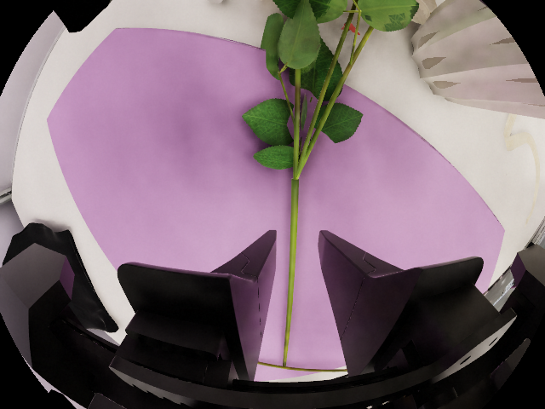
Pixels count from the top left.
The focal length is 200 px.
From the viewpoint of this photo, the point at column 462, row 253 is 16.5 centimetres away.
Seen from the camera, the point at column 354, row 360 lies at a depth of 5.3 centimetres.
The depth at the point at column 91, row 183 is 14.8 centimetres.
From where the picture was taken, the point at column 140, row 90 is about 11.9 centimetres away.
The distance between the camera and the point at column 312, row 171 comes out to 14.0 centimetres.
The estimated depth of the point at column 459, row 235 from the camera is 15.6 centimetres.
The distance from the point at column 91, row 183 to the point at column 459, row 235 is 40.0 centimetres.
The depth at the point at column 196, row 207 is 15.3 centimetres.
